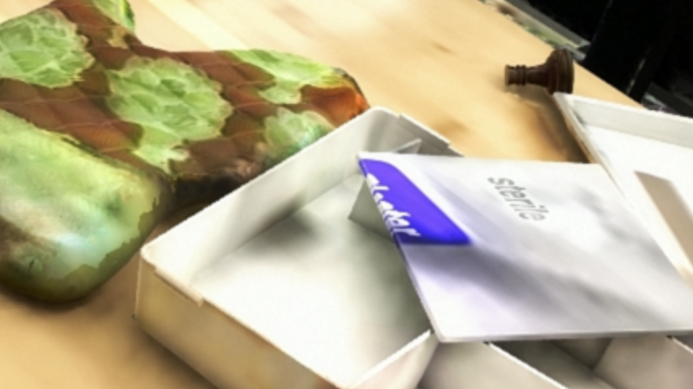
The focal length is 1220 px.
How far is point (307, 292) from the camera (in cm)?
54.6
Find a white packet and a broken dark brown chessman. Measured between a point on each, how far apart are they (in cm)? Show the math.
White packet: pixel (526, 255), depth: about 54.6 cm
Broken dark brown chessman: pixel (560, 59), depth: about 78.8 cm
Gap across the image: about 12.5 cm
Depth gap = 78.8 - 54.6 = 24.2 cm
Straight-line distance = sqrt(gap across the image^2 + depth gap^2) = sqrt(12.5^2 + 24.2^2) = 27.2 cm
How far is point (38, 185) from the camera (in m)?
0.51
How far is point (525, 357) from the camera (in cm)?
55.6
